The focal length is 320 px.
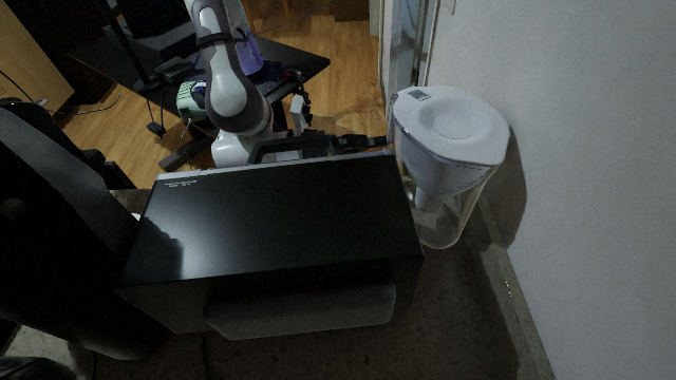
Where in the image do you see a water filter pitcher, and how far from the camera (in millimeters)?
(429, 110), 502 millimeters

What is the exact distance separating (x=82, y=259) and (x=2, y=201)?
11.1 cm

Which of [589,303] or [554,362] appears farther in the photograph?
[554,362]

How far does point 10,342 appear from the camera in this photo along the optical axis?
568 millimetres

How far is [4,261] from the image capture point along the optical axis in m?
0.315

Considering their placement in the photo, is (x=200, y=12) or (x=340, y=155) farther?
(x=200, y=12)

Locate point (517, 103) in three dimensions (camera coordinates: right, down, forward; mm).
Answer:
(256, -123, 460)

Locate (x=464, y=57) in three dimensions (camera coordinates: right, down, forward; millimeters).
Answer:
(259, -272, 661)

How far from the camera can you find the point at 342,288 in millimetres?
414

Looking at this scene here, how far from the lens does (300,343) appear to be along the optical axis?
0.535 meters

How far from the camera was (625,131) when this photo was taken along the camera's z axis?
280mm

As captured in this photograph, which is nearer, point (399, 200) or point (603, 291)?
point (603, 291)

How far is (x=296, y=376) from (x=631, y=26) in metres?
0.580

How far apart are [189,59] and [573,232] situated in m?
1.541

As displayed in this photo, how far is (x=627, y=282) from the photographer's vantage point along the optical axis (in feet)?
0.933

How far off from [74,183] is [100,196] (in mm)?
42

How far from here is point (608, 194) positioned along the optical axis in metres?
0.301

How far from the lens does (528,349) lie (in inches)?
16.48
